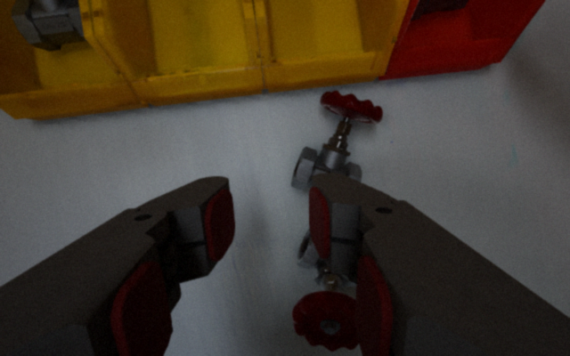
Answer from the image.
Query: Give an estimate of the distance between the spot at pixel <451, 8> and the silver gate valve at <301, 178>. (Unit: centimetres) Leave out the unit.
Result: 23.0
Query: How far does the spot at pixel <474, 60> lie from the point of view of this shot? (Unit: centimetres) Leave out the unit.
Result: 26.4
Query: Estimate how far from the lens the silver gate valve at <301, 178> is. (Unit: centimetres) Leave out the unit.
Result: 25.2
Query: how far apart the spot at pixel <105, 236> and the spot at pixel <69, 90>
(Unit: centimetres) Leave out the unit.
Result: 22.6
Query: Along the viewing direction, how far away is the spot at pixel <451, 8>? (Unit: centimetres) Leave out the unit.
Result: 26.7
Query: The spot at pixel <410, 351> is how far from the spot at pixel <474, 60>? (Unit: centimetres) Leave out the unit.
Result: 30.7
